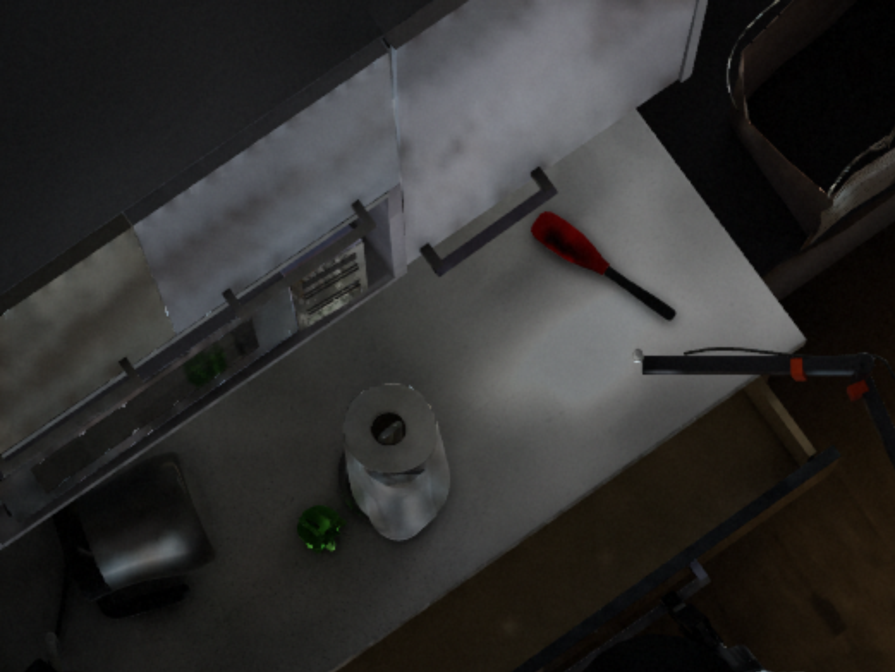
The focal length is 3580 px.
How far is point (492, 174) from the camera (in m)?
4.041
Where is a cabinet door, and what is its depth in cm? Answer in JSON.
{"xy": [198, 212], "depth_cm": 335.5}
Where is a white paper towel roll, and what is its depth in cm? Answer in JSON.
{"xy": [413, 495], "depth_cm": 441.4}
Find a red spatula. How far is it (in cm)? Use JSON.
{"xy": [571, 248], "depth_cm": 469.1}
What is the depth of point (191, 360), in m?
3.918
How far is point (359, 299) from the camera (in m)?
4.158
